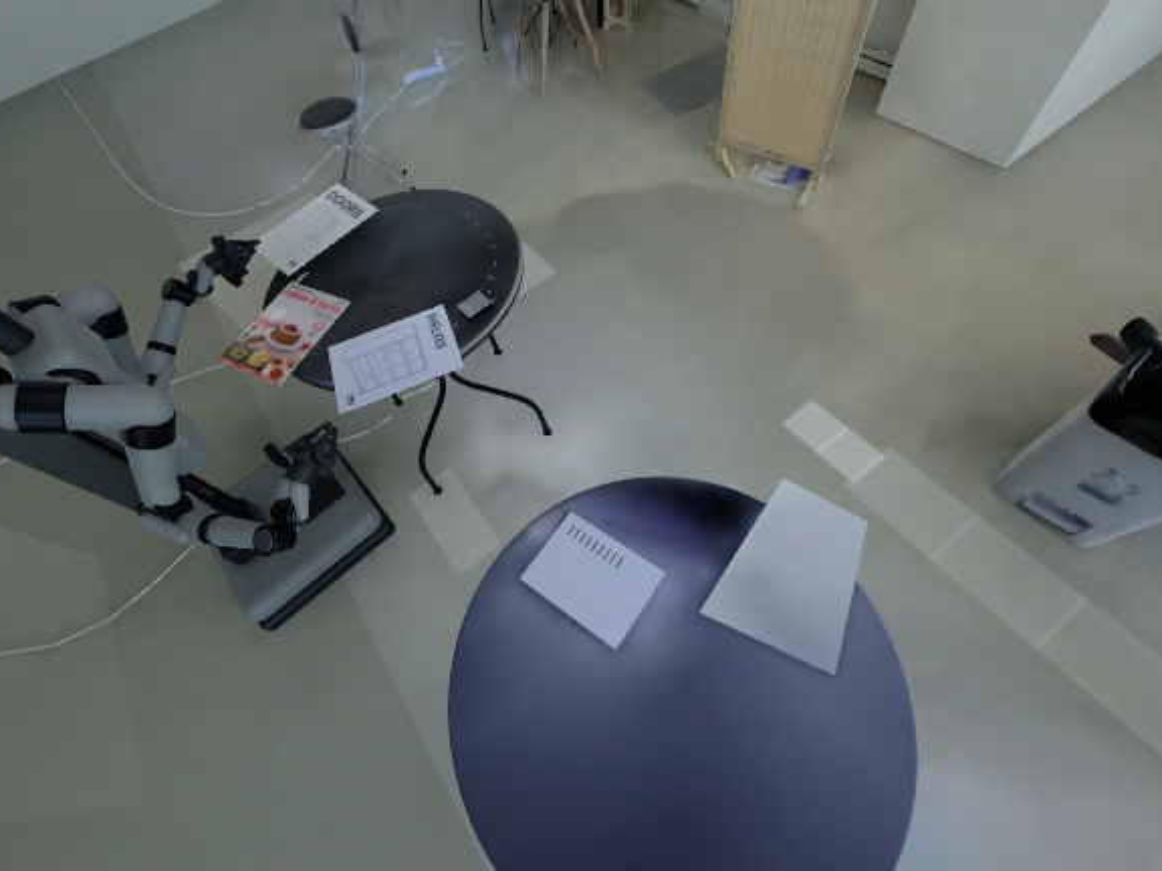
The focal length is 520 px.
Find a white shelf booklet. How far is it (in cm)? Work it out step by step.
Pixel: (402, 353)
Endpoints: (334, 381), (453, 335)
Apparent size = √((453 - 334)² + (381 - 335)²) = 128 px
Real size ≈ 29.5 cm
Depth = focal length × real size / apparent size = 520 × 29.5 / 128 = 119.8 cm
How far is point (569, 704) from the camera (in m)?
0.817
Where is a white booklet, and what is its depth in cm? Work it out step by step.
Pixel: (303, 226)
Endpoints: (269, 260), (358, 195)
Apparent size = √((358 - 269)² + (260 - 195)²) = 110 px
Real size ≈ 29.9 cm
Depth = focal length × real size / apparent size = 520 × 29.9 / 110 = 141.3 cm
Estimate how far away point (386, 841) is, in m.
1.363
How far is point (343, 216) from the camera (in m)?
1.425
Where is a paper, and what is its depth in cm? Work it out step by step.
Pixel: (789, 551)
Endpoints: (766, 644), (832, 504)
Apparent size = √((832 - 766)² + (644 - 504)²) = 155 px
Real size ≈ 26.9 cm
Depth = focal length × real size / apparent size = 520 × 26.9 / 155 = 90.2 cm
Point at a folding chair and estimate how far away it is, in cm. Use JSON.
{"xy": [333, 109], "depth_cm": 238.1}
